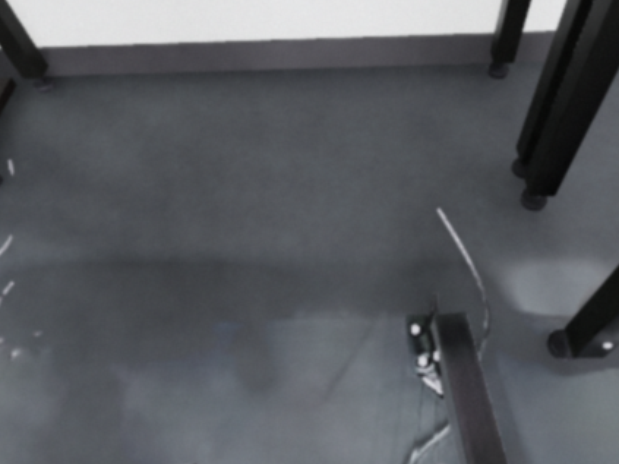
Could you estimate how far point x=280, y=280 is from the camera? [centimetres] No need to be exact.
86 cm

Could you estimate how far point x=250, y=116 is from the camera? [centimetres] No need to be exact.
111 cm

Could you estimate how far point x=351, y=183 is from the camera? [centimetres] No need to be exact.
97 cm

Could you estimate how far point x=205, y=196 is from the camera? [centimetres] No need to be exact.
99 cm

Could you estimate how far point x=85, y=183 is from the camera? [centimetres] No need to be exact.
103 cm

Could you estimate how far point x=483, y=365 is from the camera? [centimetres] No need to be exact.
75 cm

